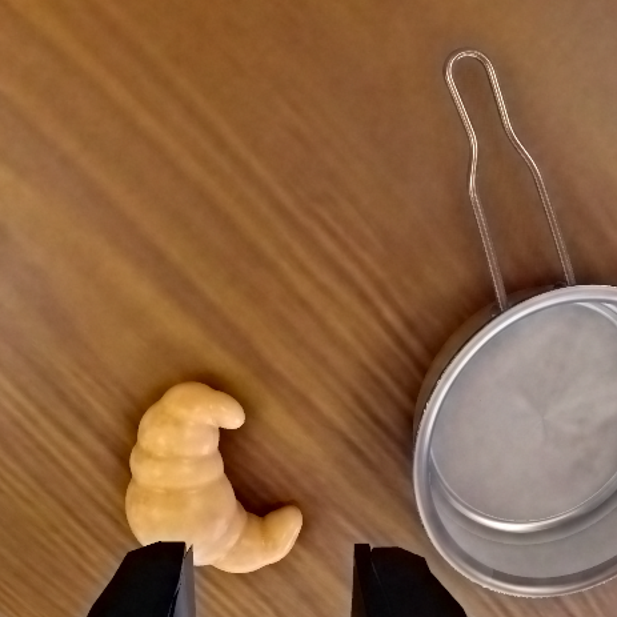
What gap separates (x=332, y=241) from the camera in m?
0.19

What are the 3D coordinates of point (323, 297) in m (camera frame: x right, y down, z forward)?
(0.004, -0.003, 0.195)

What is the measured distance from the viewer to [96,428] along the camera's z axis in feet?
0.66

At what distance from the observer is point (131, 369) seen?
19.7cm

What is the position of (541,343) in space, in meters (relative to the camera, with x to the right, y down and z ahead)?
(0.073, 0.009, 0.200)

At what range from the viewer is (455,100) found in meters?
0.15

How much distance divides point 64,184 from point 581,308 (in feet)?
0.53

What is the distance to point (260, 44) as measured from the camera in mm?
179

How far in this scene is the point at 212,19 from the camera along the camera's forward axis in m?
0.18

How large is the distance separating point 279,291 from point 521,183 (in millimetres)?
80

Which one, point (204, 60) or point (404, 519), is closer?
point (204, 60)

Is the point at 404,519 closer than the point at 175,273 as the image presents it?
No

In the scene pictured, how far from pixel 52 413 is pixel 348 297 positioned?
0.328ft

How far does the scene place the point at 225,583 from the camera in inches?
8.44

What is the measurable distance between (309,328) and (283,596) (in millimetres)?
97

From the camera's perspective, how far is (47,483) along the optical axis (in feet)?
0.67
